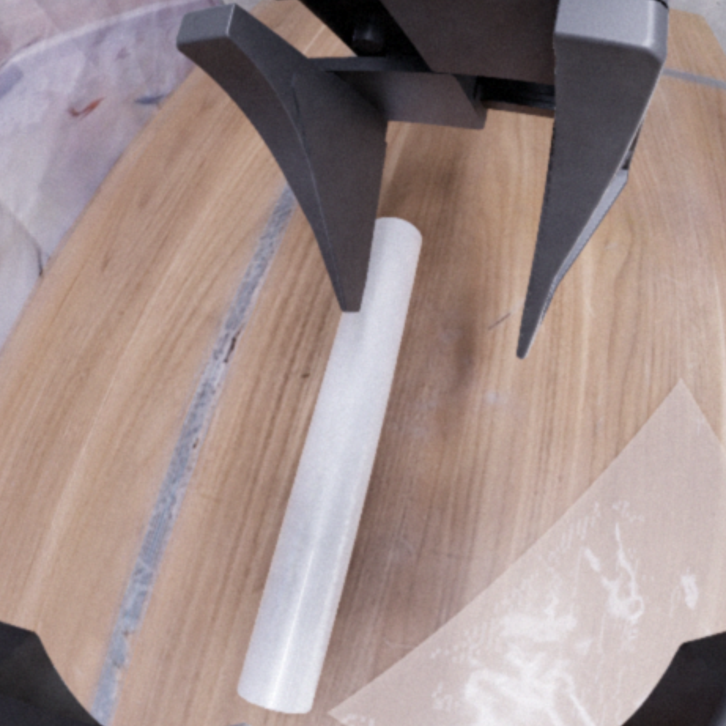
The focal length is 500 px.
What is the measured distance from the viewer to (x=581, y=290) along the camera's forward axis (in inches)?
13.25

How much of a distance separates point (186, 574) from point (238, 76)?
0.937 feet

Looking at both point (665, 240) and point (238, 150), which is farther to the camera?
point (238, 150)

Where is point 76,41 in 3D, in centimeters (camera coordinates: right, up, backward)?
(-30.8, 34.9, -40.7)

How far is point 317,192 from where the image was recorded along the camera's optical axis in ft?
0.499

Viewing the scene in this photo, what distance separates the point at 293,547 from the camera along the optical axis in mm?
249

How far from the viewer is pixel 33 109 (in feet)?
1.270

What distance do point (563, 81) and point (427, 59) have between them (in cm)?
5.0

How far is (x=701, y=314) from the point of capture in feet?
1.018

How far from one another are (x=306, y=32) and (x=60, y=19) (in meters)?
0.341

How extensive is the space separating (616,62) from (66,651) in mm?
414

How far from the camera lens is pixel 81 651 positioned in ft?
0.893

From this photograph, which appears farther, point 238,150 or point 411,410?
point 238,150

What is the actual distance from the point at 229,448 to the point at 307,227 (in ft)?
0.635

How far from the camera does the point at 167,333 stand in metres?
0.383

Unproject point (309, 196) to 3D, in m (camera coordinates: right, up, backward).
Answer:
(-0.017, 0.053, -0.154)

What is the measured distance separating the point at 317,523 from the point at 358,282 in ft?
0.431

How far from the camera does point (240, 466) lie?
1.049 feet

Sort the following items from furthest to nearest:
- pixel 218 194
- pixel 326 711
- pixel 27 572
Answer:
pixel 218 194
pixel 27 572
pixel 326 711

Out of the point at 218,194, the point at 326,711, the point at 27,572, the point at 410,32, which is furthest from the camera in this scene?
the point at 218,194

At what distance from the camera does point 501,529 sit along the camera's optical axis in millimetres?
274

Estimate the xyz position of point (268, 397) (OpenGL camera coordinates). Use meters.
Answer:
(-0.065, -0.024, -0.340)

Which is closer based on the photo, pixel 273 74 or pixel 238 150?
pixel 273 74
